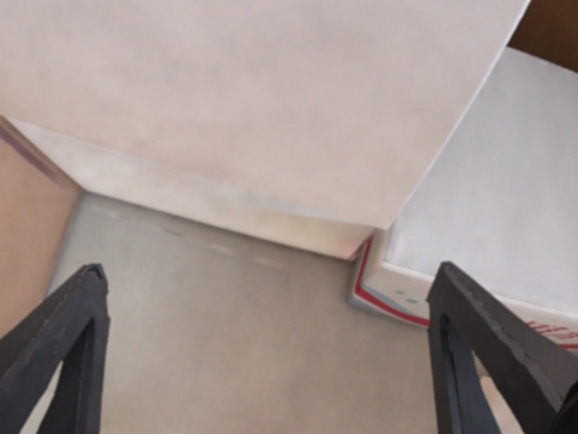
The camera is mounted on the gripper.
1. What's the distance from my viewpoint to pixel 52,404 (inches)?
The camera is 3.5 in from pixel 52,404.
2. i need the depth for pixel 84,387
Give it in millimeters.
It's roughly 91 mm from the lens.
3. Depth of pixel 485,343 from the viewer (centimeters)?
It's roughly 8.0 cm from the lens.
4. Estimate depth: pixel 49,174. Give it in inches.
Pixel 49,174 sits about 16.6 in away.
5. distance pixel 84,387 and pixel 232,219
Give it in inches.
13.0 in
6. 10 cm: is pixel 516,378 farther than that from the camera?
No
